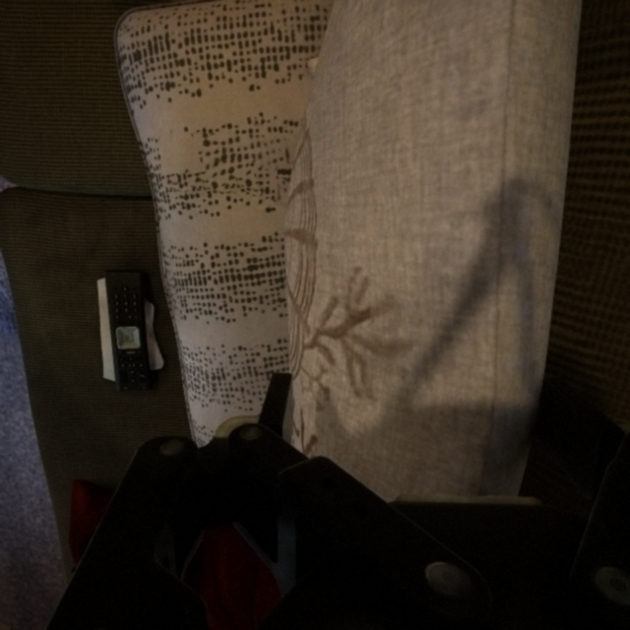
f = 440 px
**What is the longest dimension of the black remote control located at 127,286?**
I'd guess 0.194 m.

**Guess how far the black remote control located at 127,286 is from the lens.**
0.659 m, roughly.

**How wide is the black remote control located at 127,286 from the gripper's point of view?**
It's about 0.052 m across.

